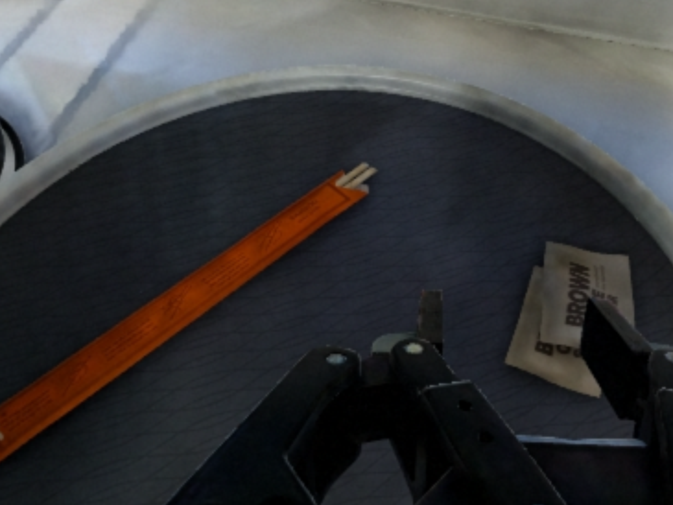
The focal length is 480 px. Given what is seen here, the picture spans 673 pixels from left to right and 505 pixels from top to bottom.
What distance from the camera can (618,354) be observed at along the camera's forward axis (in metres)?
0.12

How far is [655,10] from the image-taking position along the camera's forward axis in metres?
0.34

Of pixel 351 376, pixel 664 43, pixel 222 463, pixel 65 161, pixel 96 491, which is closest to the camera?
pixel 222 463

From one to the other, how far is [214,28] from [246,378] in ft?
0.99

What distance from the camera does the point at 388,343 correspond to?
13.2 centimetres

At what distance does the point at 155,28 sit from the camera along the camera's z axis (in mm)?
429

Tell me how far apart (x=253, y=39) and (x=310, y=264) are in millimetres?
228

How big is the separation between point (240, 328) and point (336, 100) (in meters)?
0.17

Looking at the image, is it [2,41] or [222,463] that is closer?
[222,463]

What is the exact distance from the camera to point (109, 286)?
0.29 metres

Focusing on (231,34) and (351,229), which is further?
(231,34)

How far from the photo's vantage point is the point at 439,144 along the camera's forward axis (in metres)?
0.31

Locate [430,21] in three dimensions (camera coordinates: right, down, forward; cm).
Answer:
(8.2, -20.0, 40.4)

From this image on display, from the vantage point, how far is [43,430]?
25.9cm

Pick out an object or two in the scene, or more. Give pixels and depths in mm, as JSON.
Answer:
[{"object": "sugar packet", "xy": [570, 360], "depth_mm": 231}]

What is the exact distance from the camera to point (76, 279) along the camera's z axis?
29.7cm

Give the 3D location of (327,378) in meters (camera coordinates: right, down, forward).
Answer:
(-0.001, 0.027, 0.108)

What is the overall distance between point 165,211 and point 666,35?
40.4cm
